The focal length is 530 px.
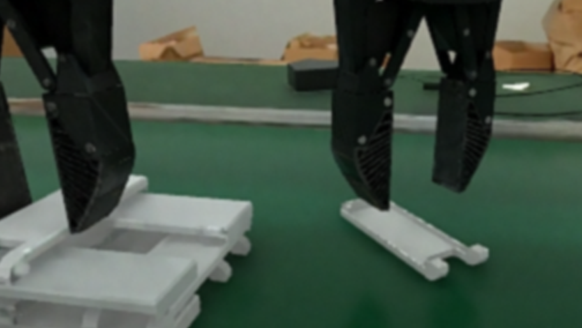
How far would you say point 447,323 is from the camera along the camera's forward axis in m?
0.25

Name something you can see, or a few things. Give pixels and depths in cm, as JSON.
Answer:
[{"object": "cover", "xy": [422, 253], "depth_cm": 31.5}]

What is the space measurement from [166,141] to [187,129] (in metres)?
0.05

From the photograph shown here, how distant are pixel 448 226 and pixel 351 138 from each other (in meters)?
0.12

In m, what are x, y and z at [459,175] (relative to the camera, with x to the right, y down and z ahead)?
(0.107, 0.007, 0.320)

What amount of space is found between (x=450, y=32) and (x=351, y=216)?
0.14m

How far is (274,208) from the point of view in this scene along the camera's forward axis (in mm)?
395

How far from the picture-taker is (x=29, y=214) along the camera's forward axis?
301 millimetres

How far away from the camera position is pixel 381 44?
27.5 cm

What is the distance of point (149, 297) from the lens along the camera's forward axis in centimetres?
23.7

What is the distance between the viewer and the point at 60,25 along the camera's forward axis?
0.842ft

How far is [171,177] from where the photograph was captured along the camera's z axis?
46.8 centimetres

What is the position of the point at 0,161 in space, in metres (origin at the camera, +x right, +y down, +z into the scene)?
(-0.143, -0.002, 0.299)

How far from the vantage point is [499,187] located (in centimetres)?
40.9
